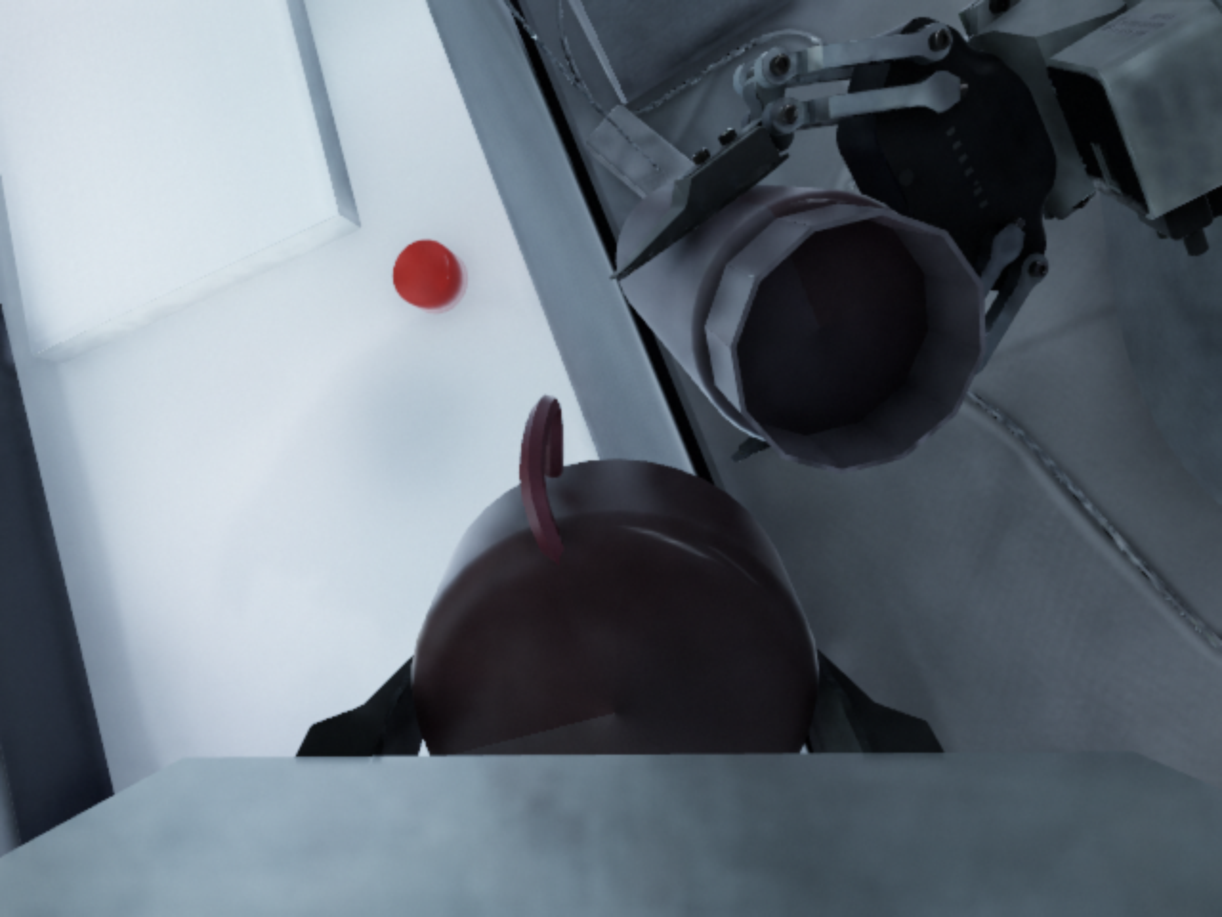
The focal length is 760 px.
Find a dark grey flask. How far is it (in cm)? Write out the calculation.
Position in the image: (837, 337)
Opposite edges: (733, 201), (928, 437)
Span in pixels = sqrt((928 - 733)^2 + (437 - 201)^2) = 306 px
Actual span: about 8.4 cm
Distance from the camera = focal length * actual span / span in pixels = 760 * 8.4 / 306 = 20.9 cm
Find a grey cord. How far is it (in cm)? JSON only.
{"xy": [1068, 484], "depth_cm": 62.5}
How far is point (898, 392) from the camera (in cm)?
21.4
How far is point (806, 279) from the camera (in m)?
0.20
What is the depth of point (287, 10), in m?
0.38
